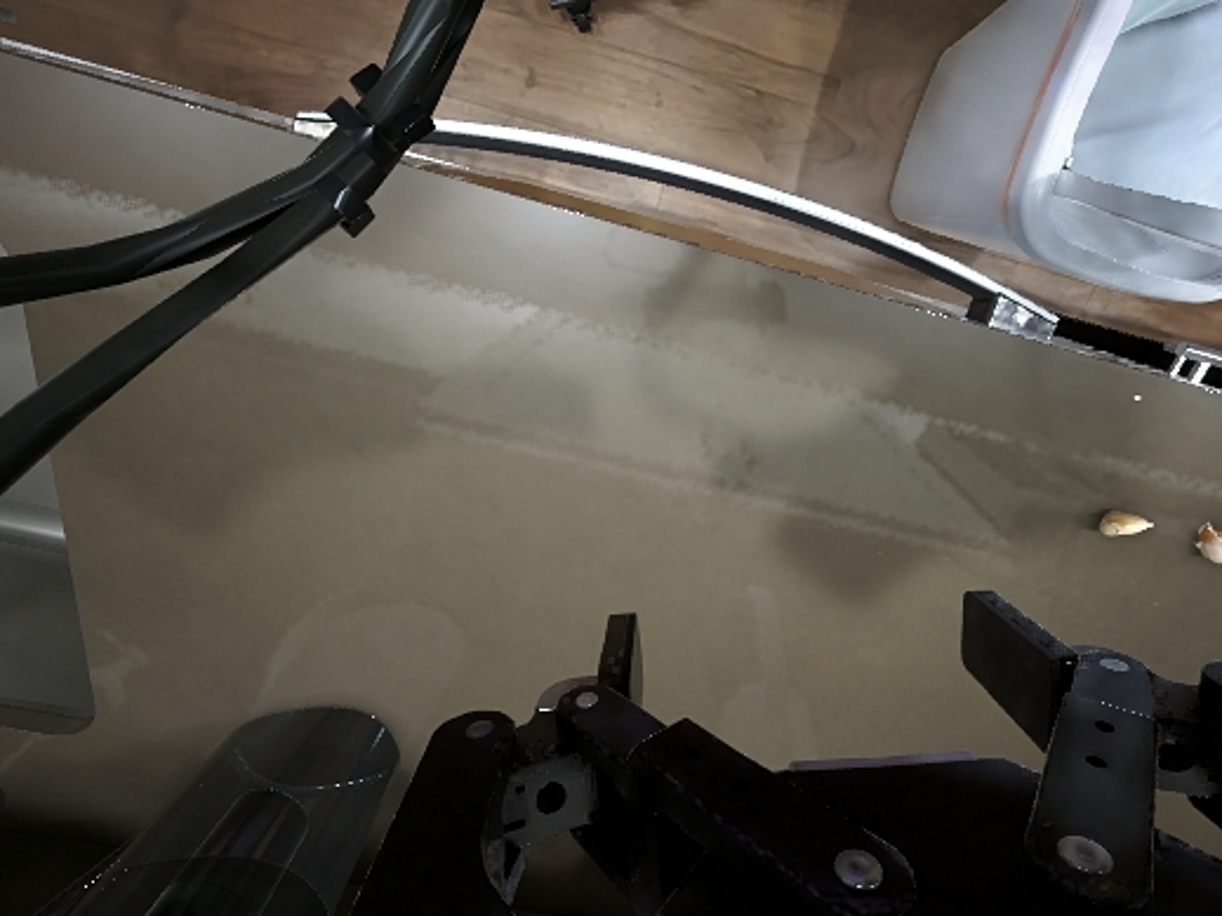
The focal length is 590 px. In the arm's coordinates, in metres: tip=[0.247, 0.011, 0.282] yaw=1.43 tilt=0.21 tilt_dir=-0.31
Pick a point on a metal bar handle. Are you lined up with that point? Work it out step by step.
Metal bar handle: at (881, 241)
Spot straight below the gripper: (732, 399)
Offset right in the picture ≈ 0.116 m
Offset up in the picture ≈ 0.082 m
Picture right, in the arm's axes = (cos(yaw), sin(yaw)) = (cos(1.43), sin(1.43)) = (0.140, 0.990)
Picture up, in the arm's axes = (-sin(yaw), cos(yaw)) = (-0.990, 0.140)
Move = offset right × picture right + offset up × picture up = 0.116 × (0.140, 0.990) + 0.082 × (-0.990, 0.140) = (-0.065, 0.126) m
Target = tip + move = (0.247, 0.011) + (-0.065, 0.126) = (0.182, 0.137) m
Distance to move = √((-0.065)² + 0.126²) = 0.142 m
Lined up (within 0.02 m)? 0.142 ≥ 0.02, so no
